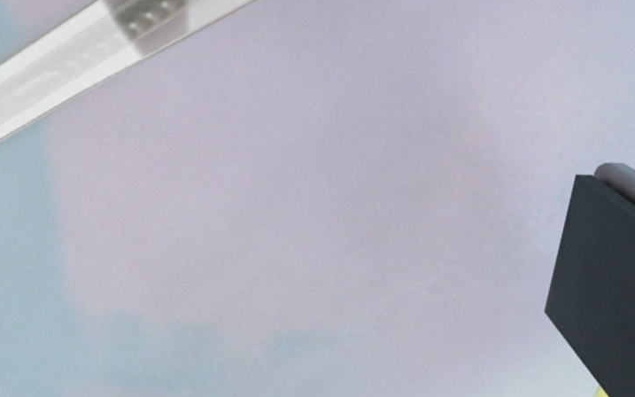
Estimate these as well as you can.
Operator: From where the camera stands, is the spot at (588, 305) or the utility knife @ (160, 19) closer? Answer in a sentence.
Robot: Of the two, the spot at (588, 305) and the utility knife @ (160, 19), the one nearest the camera is the spot at (588, 305).
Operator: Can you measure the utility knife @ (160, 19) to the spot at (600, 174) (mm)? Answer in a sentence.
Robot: distance from the utility knife @ (160, 19) to the spot at (600, 174) is roughly 107mm
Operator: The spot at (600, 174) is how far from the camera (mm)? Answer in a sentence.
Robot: The spot at (600, 174) sits 78mm from the camera.
